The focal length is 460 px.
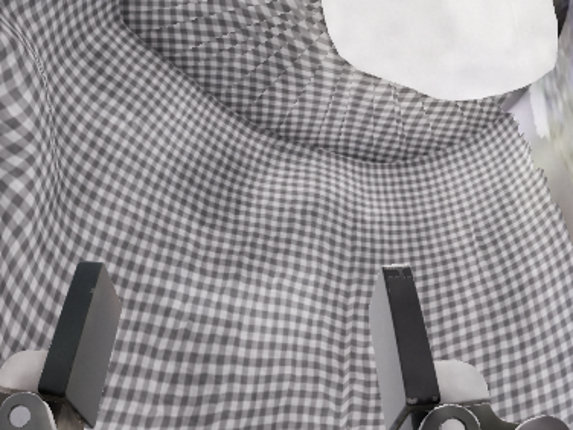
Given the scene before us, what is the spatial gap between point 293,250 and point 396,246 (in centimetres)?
7.5

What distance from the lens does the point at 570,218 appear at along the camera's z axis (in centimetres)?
22.5

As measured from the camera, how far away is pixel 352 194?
326 millimetres

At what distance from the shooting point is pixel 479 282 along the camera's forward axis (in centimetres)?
26.4

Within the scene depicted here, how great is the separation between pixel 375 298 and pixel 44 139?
132 mm

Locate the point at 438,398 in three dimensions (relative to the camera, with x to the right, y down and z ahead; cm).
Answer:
(3.0, 3.7, 8.3)

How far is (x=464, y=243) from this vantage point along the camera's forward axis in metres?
0.29

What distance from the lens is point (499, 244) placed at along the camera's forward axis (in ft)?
0.88

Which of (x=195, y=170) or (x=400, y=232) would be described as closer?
(x=195, y=170)

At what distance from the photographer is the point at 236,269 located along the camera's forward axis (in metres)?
0.25

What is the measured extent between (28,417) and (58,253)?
0.314ft

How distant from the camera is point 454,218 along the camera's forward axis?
0.30 meters

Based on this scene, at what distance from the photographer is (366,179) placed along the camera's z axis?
34.3 cm

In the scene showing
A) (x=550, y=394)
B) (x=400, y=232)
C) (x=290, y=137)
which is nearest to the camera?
(x=550, y=394)

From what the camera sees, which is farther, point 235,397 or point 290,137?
point 290,137

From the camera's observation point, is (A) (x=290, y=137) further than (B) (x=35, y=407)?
Yes

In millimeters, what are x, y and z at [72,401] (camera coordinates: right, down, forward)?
(-45, 40, 85)

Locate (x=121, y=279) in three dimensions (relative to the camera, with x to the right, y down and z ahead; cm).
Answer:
(-7.3, 3.0, 19.3)

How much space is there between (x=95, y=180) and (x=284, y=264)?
118mm

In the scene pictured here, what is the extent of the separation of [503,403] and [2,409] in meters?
0.23

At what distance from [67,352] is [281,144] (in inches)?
10.24

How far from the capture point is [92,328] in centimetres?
9.9

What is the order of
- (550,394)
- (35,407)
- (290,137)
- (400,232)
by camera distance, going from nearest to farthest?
1. (35,407)
2. (550,394)
3. (400,232)
4. (290,137)
